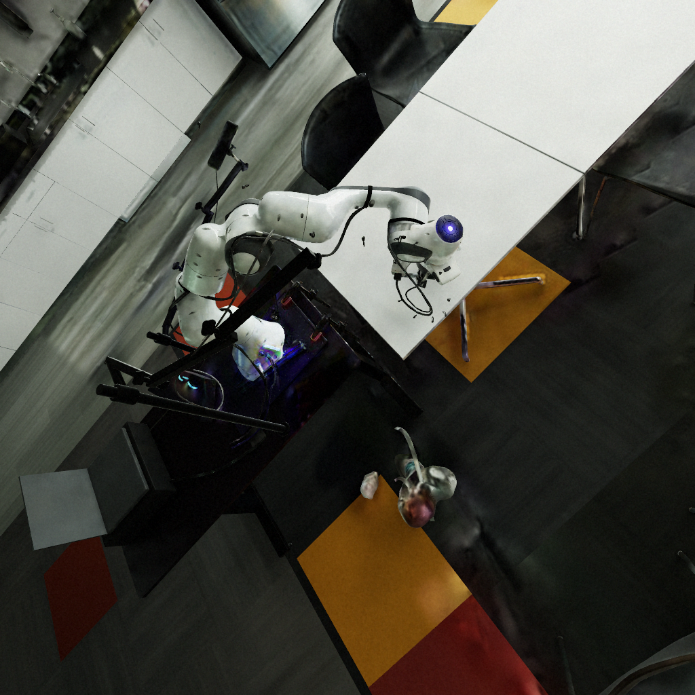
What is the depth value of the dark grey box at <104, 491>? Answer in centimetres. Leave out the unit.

167

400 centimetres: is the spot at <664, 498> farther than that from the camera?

No

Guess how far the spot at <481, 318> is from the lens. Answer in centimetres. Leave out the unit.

206

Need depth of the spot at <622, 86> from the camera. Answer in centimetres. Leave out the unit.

130

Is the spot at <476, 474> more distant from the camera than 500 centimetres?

No

